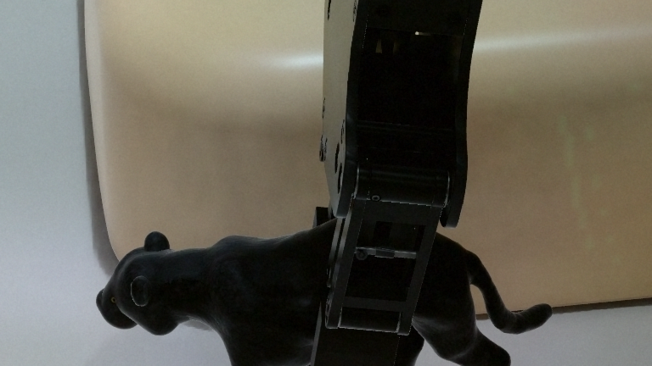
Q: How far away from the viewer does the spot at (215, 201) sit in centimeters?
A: 57.5 centimetres
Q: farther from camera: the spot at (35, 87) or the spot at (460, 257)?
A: the spot at (35, 87)
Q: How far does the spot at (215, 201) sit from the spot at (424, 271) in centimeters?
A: 12.6 centimetres
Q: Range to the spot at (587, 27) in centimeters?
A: 56.6 centimetres
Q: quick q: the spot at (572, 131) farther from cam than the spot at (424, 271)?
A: yep
